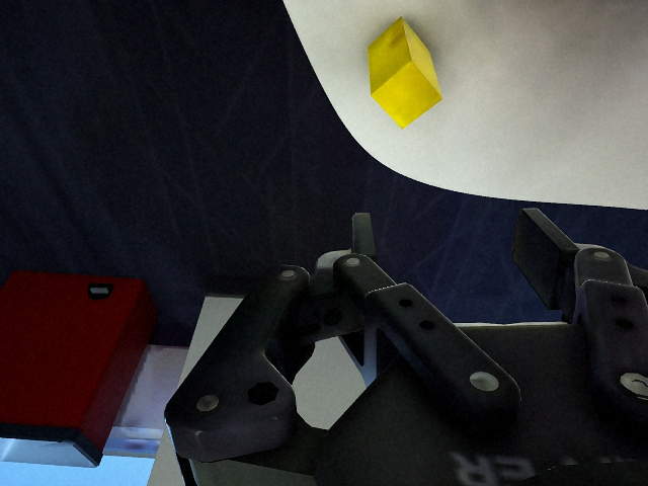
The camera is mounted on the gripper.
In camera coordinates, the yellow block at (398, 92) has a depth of 9.1 inches.
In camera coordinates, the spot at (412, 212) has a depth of 54.3 inches.
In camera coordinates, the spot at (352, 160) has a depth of 49.0 inches.
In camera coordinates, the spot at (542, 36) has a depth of 10.5 inches.
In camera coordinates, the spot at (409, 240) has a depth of 58.0 inches.
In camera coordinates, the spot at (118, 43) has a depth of 40.7 inches.
